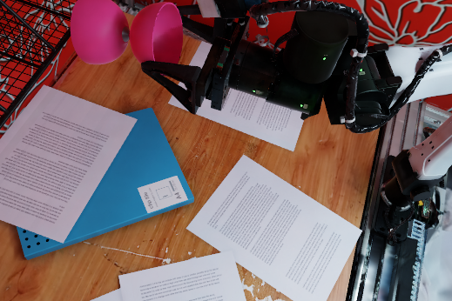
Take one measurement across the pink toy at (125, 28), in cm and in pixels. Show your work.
Real size ≈ 13.2 cm
Edges: (70, 28), (182, 28)
Apparent size = 182 - 70 = 112 px
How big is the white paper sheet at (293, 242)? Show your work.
Real size ≈ 29.7 cm
Edges: (215, 190), (340, 273)
Apparent size = sqrt((340 - 215)^2 + (273 - 190)^2) = 150 px
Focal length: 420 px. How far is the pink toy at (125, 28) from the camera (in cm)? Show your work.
Distance from the camera = focal length * real size / apparent size = 420 * 13.2 / 112 = 49.5 cm
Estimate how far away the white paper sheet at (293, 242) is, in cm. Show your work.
Distance from the camera = focal length * real size / apparent size = 420 * 29.7 / 150 = 83.2 cm
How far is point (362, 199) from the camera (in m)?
0.914
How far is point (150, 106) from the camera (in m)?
0.918
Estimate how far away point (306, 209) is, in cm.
87.5
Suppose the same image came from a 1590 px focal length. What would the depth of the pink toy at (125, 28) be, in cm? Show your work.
Distance from the camera = focal length * real size / apparent size = 1590 * 13.2 / 112 = 187.4 cm
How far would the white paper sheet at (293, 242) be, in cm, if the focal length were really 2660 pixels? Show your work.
Distance from the camera = focal length * real size / apparent size = 2660 * 29.7 / 150 = 526.7 cm
